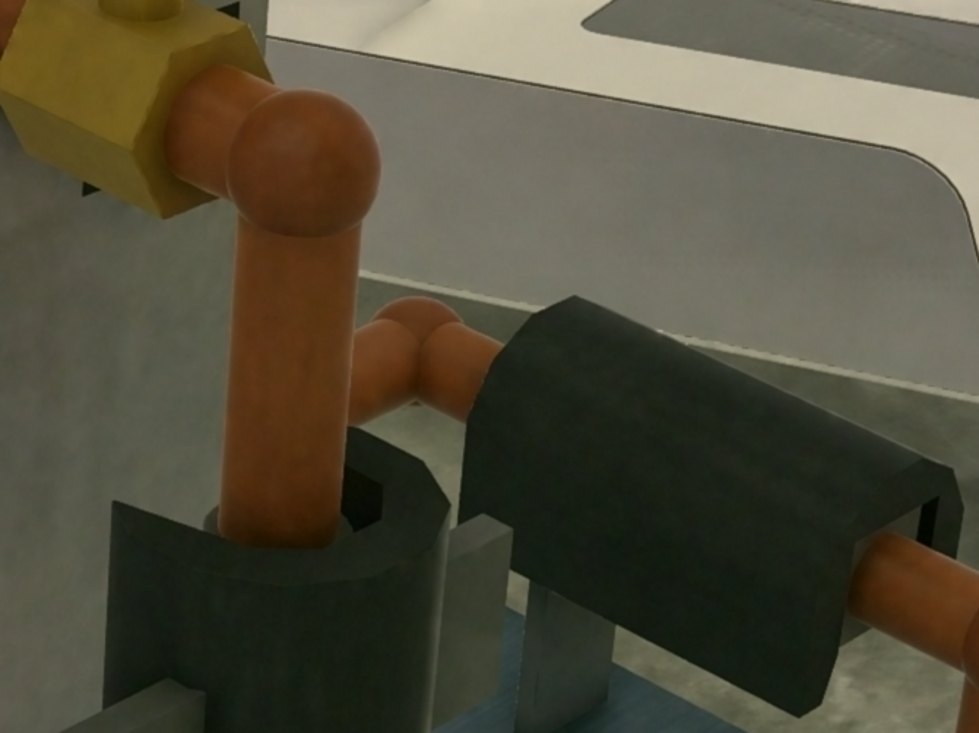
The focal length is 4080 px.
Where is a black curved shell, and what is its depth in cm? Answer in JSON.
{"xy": [593, 443], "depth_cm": 68.6}
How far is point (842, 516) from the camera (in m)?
0.661
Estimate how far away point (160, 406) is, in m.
0.602
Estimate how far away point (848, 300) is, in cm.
76.5
